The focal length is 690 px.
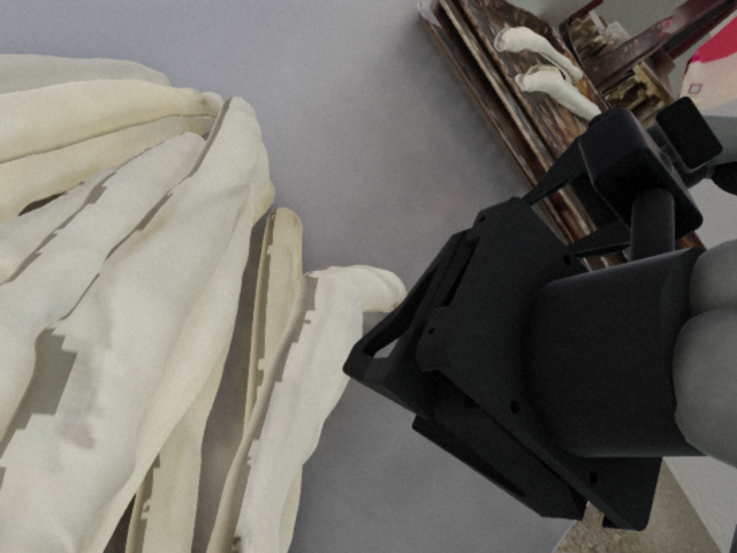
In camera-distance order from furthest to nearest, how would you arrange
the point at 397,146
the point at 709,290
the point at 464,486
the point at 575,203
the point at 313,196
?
the point at 575,203 > the point at 397,146 > the point at 313,196 > the point at 464,486 > the point at 709,290

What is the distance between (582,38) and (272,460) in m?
1.412

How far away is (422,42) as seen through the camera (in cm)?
92.9

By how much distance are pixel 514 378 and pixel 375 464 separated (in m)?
0.219

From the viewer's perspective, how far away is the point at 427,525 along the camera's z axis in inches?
16.02

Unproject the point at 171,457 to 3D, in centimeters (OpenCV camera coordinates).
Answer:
(-8.0, 7.4, 28.1)

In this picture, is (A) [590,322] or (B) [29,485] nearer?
(A) [590,322]

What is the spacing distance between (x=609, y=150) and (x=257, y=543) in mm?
195

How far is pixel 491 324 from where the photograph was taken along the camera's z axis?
20.1 cm

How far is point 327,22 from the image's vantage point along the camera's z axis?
0.721 m

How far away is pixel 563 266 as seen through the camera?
227mm

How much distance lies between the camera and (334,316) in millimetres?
353

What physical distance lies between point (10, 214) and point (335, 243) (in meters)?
0.244

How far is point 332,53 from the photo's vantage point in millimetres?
686

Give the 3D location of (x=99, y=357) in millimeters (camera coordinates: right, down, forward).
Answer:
(-94, 28, 242)

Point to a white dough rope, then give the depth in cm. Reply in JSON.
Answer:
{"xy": [129, 316], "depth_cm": 25.8}

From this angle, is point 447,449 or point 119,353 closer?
point 119,353

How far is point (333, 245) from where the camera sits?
49.7 centimetres
